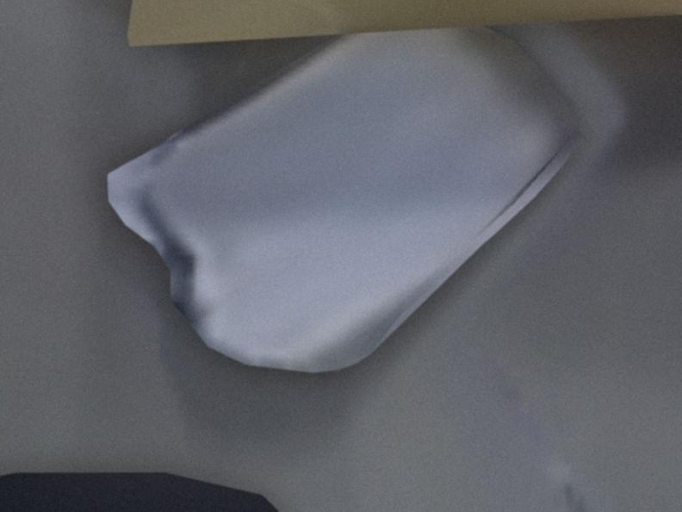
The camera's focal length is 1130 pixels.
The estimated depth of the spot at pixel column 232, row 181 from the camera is 14.0 cm.
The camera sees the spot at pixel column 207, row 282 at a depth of 13.4 cm.
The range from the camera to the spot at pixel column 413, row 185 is 14.6 cm.
